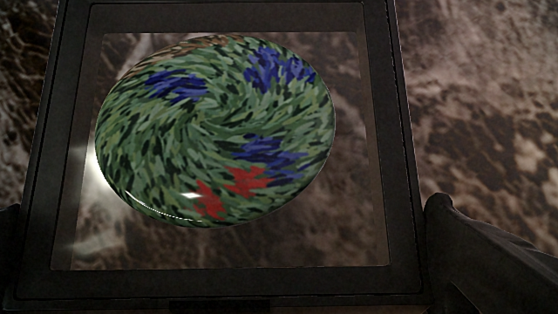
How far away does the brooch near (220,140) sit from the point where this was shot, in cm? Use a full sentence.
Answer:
The range from the camera to the brooch near (220,140) is 10.1 cm.
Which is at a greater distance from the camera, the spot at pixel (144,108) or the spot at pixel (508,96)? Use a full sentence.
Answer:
Comparing how far the spot at pixel (144,108) and the spot at pixel (508,96) are from the camera, the farther is the spot at pixel (508,96).
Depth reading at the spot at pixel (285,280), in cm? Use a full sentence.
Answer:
From where the picture was taken, the spot at pixel (285,280) is about 9.6 cm away.
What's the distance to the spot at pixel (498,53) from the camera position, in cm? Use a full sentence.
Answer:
The z-distance from the camera to the spot at pixel (498,53) is 17.1 cm.
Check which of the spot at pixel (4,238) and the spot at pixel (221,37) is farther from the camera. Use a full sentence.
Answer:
Measured from the camera, the farther of the spot at pixel (4,238) and the spot at pixel (221,37) is the spot at pixel (221,37).
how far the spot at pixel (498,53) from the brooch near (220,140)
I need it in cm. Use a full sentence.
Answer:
The 3D distance between the spot at pixel (498,53) and the brooch near (220,140) comes to 10.5 cm.
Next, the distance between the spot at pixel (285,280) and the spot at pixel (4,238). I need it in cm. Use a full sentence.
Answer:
Measured point to point, the spot at pixel (285,280) and the spot at pixel (4,238) are 4.7 cm apart.
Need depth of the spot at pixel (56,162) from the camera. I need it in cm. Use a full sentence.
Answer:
The estimated depth of the spot at pixel (56,162) from the camera is 10.5 cm.
